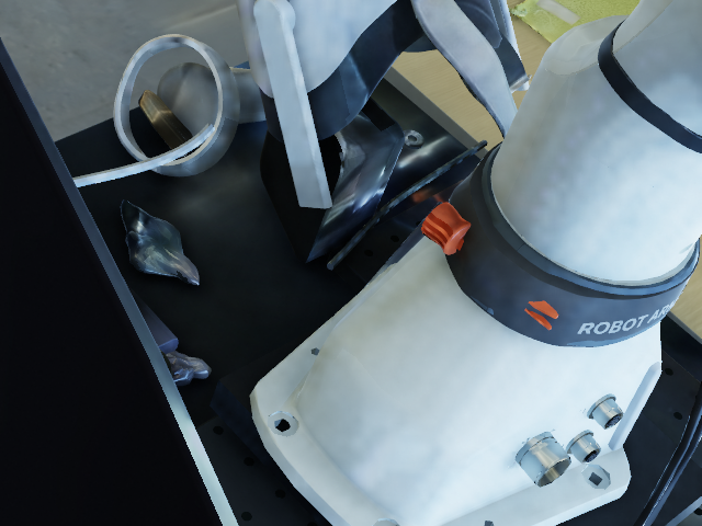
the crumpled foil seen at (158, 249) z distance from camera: 94.4 centimetres
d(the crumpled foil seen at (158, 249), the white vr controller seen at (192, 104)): 12.1 centimetres
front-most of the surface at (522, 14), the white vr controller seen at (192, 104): The white vr controller seen at (192, 104)
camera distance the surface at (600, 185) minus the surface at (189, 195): -28.6 centimetres
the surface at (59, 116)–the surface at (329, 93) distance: 139.4 centimetres
